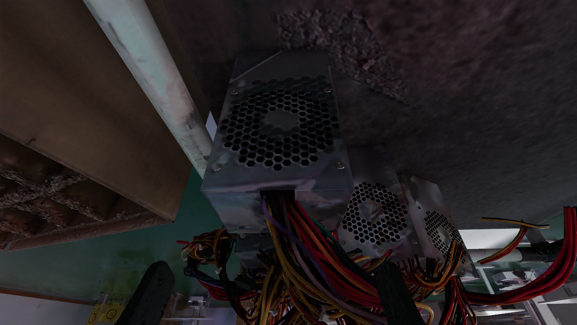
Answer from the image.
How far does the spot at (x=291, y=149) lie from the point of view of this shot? 138 millimetres.
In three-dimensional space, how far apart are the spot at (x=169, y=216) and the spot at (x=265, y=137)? 198 millimetres.
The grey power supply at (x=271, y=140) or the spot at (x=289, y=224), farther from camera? The grey power supply at (x=271, y=140).
